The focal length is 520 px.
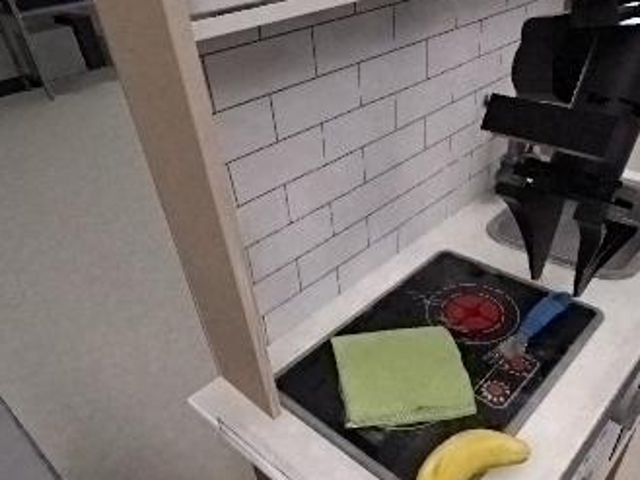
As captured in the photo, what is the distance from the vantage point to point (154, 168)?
0.355m

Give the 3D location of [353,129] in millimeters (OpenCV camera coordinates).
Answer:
(37, -97, 485)

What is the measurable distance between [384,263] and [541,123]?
0.283 meters

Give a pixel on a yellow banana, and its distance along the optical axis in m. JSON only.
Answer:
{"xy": [454, 453], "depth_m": 0.331}

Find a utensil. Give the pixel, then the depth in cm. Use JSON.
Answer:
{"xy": [545, 313], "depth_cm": 45.5}

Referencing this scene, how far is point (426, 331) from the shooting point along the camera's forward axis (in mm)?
470

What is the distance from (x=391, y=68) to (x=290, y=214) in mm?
168

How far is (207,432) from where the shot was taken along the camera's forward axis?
1.246 metres

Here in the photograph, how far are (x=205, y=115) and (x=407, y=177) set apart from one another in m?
0.321

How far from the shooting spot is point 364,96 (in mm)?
482

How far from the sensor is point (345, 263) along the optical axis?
54.0 centimetres

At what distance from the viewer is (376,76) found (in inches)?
19.08

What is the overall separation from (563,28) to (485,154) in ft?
0.900

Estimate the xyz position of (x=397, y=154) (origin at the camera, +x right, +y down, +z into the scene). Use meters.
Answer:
(0.088, -0.084, 0.544)

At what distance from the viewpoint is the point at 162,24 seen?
267mm

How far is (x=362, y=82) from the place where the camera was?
0.475 m

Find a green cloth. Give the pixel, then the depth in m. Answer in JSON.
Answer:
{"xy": [393, 379], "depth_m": 0.425}
